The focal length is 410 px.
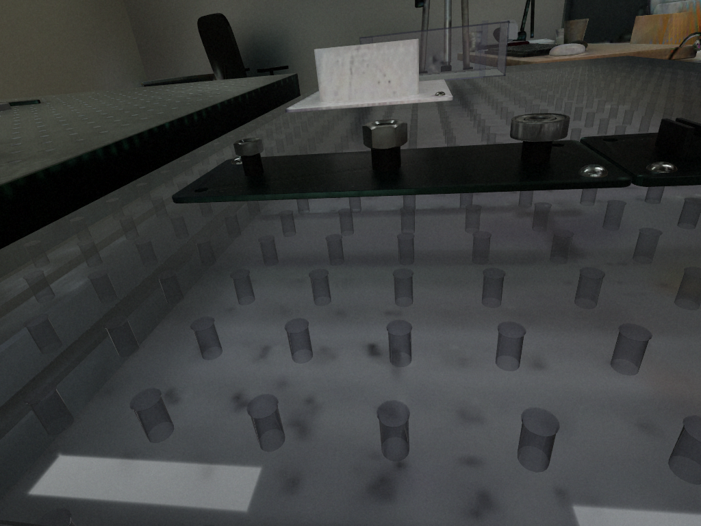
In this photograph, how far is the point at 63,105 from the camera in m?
0.52

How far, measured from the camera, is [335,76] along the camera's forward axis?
0.44 metres

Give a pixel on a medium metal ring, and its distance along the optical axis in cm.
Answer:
(393,135), 18.6 cm

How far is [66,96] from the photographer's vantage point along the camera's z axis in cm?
65.3

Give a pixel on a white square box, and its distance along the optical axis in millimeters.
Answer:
(343,78), 436 millimeters

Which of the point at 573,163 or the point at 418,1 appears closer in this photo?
the point at 573,163

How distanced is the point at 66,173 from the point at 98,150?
0.096 feet

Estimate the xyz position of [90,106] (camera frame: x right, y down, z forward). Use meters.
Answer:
(-0.300, -0.180, 0.468)

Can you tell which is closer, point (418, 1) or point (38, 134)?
point (38, 134)

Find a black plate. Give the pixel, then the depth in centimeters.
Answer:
(560, 168), 17.7 centimeters

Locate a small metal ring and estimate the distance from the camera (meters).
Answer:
(256, 144), 0.203 meters

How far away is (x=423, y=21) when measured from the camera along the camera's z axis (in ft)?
4.24

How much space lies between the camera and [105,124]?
0.33 meters

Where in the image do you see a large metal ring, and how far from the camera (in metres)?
(540, 126), 0.173 metres

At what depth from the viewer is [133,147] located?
0.27m

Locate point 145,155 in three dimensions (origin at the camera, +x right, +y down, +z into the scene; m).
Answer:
(-0.144, -0.076, 0.285)

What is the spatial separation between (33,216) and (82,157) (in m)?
0.05

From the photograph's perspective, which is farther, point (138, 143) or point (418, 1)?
point (418, 1)

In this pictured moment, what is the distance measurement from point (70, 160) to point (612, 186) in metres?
0.27

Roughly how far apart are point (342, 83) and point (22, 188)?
12.79 inches

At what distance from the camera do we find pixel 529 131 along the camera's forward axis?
176 mm

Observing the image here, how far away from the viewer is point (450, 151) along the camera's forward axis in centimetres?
21.9
